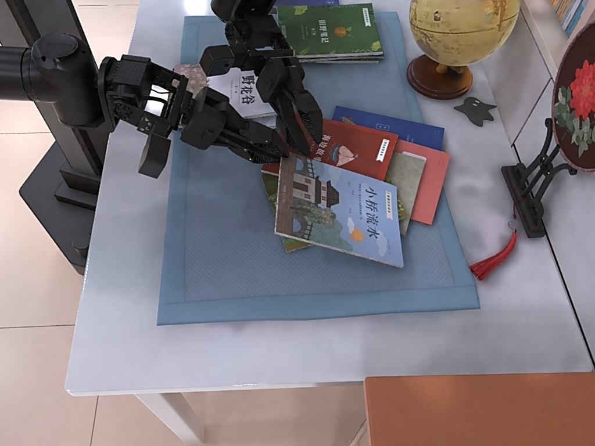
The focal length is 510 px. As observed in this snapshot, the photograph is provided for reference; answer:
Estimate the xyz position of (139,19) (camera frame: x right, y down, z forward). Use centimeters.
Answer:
(-37.4, -48.0, 119.7)

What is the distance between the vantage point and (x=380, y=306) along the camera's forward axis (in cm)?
81.4

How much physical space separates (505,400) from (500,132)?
0.66 m

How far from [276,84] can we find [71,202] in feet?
2.74

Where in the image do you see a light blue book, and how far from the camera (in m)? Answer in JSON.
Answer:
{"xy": [358, 223], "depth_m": 0.827}

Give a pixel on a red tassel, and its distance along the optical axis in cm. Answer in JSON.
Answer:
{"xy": [477, 269], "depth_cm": 85.2}

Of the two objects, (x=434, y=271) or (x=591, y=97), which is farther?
(x=434, y=271)

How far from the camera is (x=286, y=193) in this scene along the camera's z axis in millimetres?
801

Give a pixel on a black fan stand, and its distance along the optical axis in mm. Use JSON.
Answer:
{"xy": [529, 210], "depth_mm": 904}

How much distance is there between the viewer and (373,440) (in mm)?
490

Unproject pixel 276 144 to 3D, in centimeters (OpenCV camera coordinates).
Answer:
(-3.4, -12.4, 80.3)

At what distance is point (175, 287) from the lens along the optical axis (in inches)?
32.47

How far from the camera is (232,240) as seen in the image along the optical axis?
87.3 centimetres

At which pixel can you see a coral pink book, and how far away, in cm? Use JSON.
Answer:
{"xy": [436, 177], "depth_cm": 93.8}

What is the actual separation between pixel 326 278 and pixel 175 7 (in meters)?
0.80

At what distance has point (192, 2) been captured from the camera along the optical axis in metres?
1.24

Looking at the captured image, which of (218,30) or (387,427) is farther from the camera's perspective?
(218,30)

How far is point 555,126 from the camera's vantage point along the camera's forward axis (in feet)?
2.69

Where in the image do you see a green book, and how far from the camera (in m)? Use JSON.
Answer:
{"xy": [308, 30], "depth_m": 1.134}

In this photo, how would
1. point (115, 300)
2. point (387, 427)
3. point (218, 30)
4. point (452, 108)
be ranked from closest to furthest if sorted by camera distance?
point (387, 427)
point (115, 300)
point (452, 108)
point (218, 30)

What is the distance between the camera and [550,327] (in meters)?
0.81

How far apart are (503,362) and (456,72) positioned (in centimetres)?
62.1
